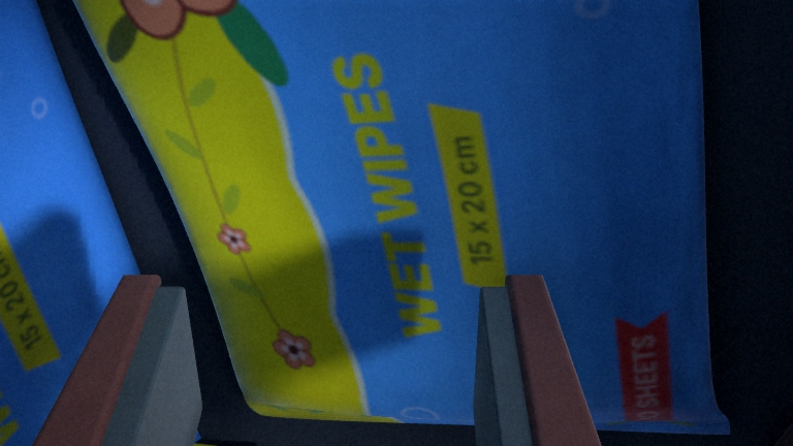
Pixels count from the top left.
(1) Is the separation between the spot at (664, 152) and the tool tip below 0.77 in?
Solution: no
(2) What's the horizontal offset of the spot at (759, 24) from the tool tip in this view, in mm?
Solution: 52 to the right
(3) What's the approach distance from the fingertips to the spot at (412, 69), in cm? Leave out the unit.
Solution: 2.2
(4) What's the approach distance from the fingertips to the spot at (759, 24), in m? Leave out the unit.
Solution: 0.025
